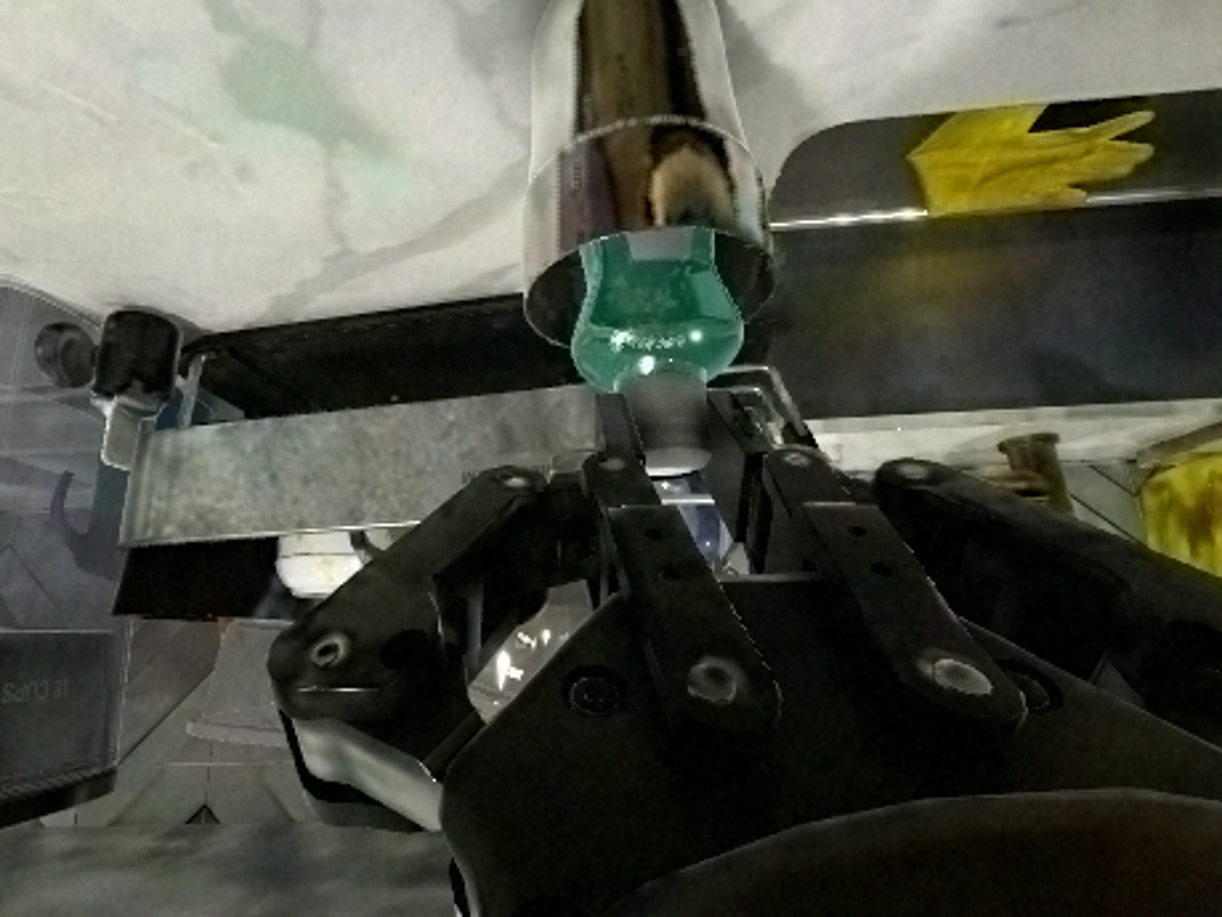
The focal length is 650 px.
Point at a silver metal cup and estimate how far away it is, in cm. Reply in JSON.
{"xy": [641, 33], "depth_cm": 16.8}
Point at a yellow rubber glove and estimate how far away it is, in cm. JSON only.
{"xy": [976, 152], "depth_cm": 59.1}
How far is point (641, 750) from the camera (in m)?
0.070
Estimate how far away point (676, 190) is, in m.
0.149
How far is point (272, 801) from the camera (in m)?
0.711
